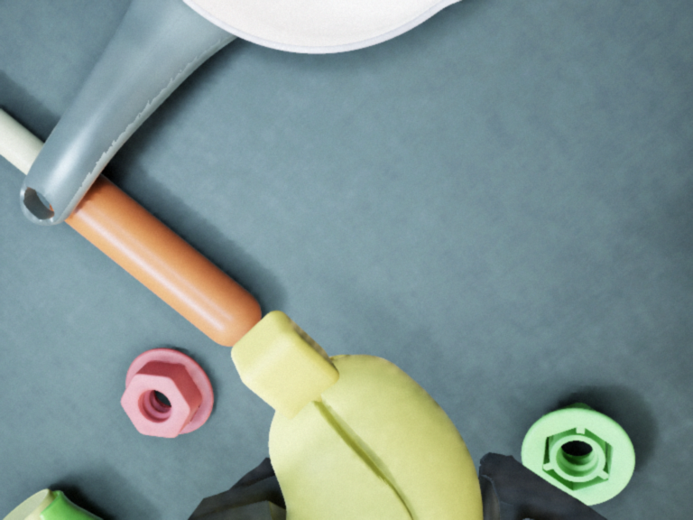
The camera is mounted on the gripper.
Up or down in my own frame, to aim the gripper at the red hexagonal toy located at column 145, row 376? It's down.
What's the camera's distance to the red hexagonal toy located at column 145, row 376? Maybe 11.4 inches.
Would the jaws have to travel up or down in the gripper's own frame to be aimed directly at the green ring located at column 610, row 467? The gripper should go down.
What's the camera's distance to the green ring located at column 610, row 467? Maybe 10.1 inches.
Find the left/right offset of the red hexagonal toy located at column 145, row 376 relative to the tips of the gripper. From here, 3.0 inches left.
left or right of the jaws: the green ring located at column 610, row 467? I'm going with right.
